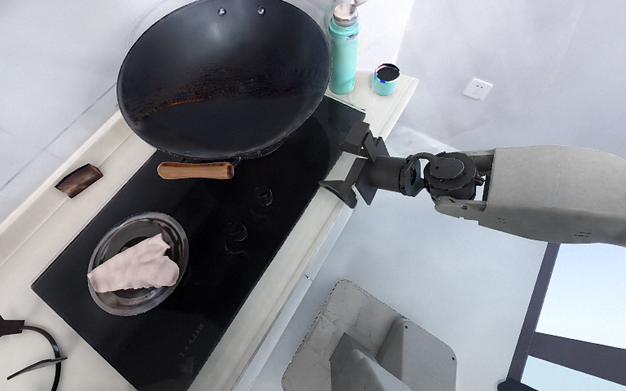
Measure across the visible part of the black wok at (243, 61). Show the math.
Physical size: about 42.4 cm
Opposite edges: (141, 138), (308, 14)
Size in pixels = sqrt((308 - 141)^2 + (138 - 14)^2) = 208 px
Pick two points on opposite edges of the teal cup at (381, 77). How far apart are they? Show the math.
Physical size: about 6.1 cm
Opposite edges: (373, 75), (396, 83)
Size in pixels = sqrt((396 - 373)^2 + (83 - 75)^2) = 24 px
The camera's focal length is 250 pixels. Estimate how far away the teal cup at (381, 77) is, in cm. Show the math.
Depth = focal length * physical size / size in pixels = 250 * 6.1 / 24 = 63.5 cm
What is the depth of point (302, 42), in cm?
56.0
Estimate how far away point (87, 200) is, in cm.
60.1
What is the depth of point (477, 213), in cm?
32.4
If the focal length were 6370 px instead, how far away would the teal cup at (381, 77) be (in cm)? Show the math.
Depth = focal length * physical size / size in pixels = 6370 * 6.1 / 24 = 1619.0 cm
